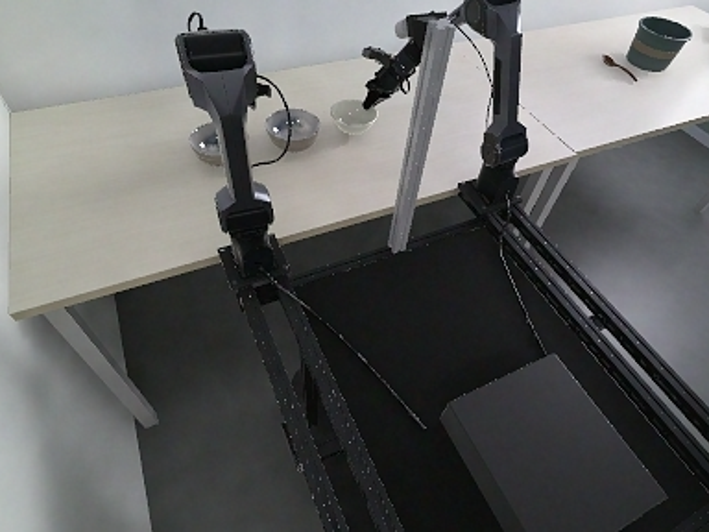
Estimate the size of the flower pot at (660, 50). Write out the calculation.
True size ≈ 22.6 cm
Edges: (649, 71), (669, 18)
Size in the image = √((669 - 649)² + (71 - 18)²) = 57 px
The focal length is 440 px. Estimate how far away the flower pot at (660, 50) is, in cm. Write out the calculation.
Distance from the camera = focal length · true size / size in the image = 440 · 22.6 / 57 = 174.5 cm
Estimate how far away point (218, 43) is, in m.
0.587
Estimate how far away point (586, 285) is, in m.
0.972
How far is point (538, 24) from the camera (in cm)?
182.2
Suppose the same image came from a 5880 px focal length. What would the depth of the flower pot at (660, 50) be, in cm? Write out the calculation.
Distance from the camera = focal length · true size / size in the image = 5880 · 22.6 / 57 = 2331.4 cm
